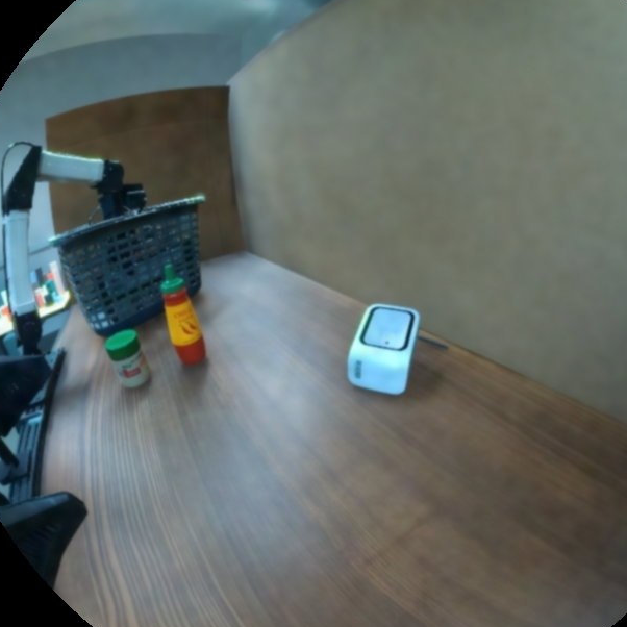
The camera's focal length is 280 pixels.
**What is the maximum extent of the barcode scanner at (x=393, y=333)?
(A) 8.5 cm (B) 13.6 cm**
B

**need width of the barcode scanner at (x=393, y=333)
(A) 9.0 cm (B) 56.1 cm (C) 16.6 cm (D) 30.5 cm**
A

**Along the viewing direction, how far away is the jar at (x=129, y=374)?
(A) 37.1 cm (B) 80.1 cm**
A

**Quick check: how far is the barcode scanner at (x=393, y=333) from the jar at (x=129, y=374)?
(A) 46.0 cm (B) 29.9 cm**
A

